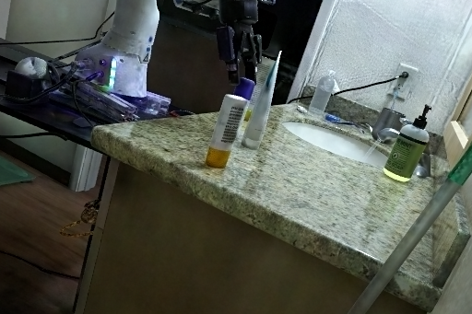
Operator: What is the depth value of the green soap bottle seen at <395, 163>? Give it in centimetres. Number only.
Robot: 105.0
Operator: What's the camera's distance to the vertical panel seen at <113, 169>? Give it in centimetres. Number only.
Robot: 74.2
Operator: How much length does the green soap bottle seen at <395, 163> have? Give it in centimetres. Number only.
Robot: 12.7
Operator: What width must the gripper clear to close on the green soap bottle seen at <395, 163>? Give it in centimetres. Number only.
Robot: 6.7
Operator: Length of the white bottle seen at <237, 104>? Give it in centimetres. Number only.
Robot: 8.7
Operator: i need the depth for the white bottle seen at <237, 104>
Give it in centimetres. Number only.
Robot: 67.9
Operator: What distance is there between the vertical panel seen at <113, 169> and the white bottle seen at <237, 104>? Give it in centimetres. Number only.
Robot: 23.7
